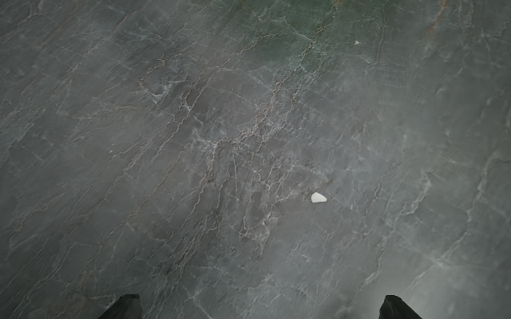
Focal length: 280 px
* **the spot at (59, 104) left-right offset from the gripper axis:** 184 mm to the left
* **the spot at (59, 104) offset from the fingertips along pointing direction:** 197 mm
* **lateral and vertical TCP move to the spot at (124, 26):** 137 mm to the left and 75 mm up
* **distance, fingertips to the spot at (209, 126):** 186 mm
